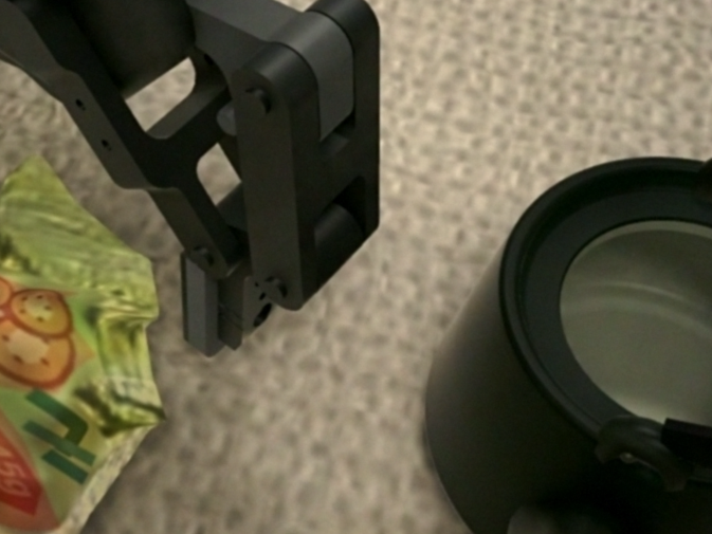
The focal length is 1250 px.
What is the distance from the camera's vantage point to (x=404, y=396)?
0.302 meters

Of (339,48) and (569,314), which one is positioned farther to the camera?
(569,314)

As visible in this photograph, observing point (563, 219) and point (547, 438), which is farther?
point (563, 219)

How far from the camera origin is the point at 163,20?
20.3 cm

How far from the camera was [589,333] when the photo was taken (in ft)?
1.016

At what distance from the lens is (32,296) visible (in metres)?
0.271

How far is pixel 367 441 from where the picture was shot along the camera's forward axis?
294mm

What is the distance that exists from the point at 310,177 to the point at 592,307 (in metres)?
0.126

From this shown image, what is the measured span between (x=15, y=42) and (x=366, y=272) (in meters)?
0.129

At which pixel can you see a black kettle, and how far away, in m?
(669, 367), 0.306 m

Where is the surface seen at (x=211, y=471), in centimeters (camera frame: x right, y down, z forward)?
(-3.3, 4.7, 28.6)

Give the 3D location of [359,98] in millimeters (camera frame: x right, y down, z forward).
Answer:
(1, -28, 210)

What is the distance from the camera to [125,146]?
0.731 feet

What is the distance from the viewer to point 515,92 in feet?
1.191

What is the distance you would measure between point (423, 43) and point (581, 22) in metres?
0.049

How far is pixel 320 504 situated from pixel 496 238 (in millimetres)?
90

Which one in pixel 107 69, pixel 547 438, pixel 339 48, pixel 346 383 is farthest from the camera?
pixel 346 383

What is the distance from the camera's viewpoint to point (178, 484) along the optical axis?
0.283m
